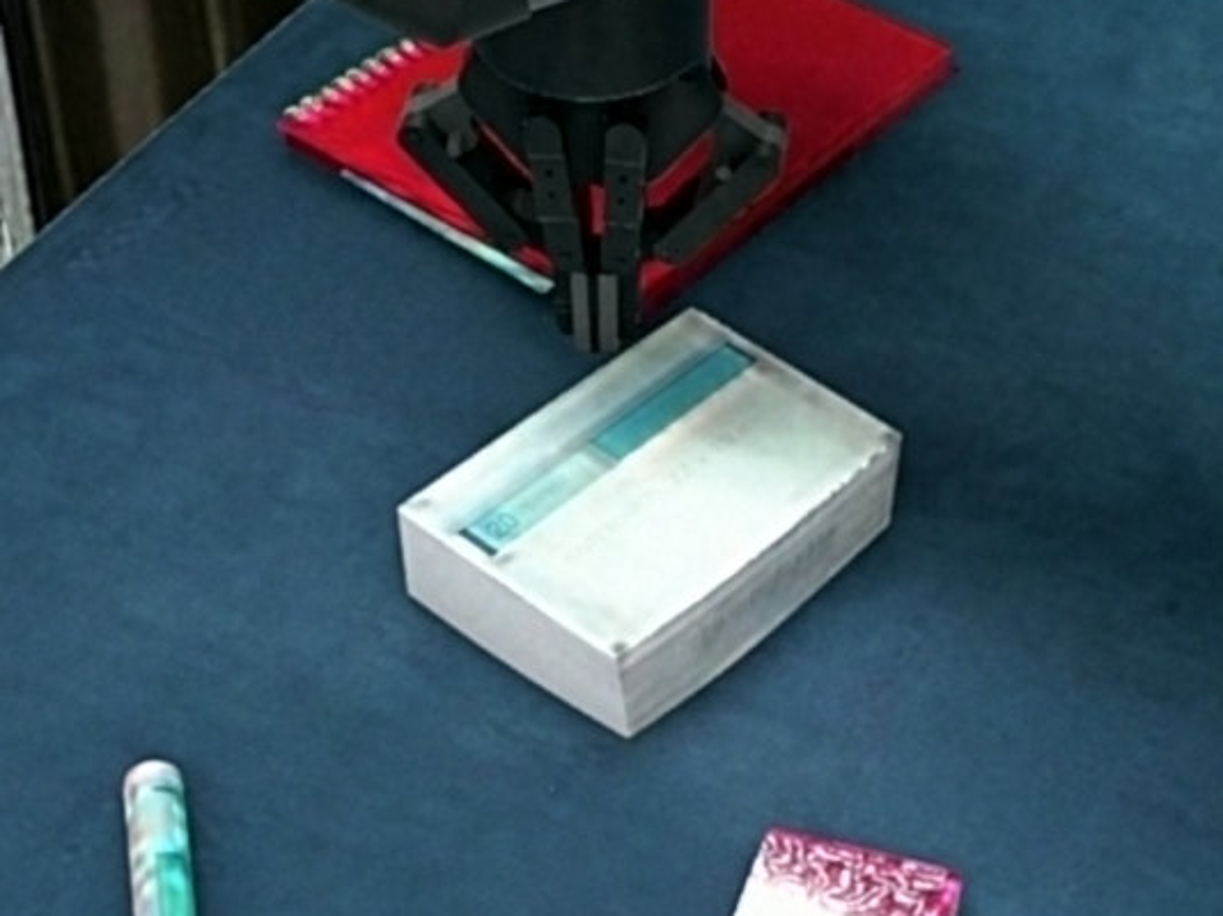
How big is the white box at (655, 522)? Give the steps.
Real size ≈ 14.3 cm
Edges: (482, 644), (837, 396)
Apparent size = √((837 − 482)² + (644 − 396)²) = 433 px
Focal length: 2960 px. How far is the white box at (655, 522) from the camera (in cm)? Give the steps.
Distance from the camera = focal length × real size / apparent size = 2960 × 14.3 / 433 = 97.8 cm
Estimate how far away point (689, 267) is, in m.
1.082
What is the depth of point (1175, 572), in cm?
98.4
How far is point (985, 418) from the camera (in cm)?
103.5
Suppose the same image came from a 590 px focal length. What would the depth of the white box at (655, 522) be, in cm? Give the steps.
Distance from the camera = focal length × real size / apparent size = 590 × 14.3 / 433 = 19.5 cm
